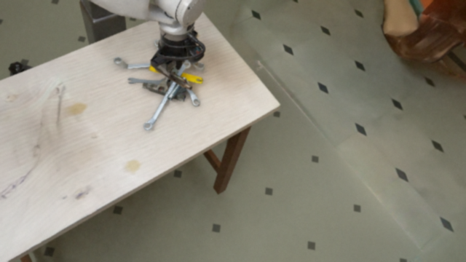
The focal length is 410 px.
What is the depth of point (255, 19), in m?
2.315
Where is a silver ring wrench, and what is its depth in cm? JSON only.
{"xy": [151, 123], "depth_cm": 106.4}
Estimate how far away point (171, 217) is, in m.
1.702
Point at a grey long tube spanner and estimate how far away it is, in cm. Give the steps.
Pixel: (151, 86)
Edge pixels: (142, 84), (165, 92)
Size in the image = sqrt((165 - 142)**2 + (92 - 84)**2) = 24 px
Physical size ~ 6.7 cm
Depth = focal length * physical size / size in the image = 410 * 6.7 / 24 = 114.5 cm
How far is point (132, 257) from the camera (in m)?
1.602
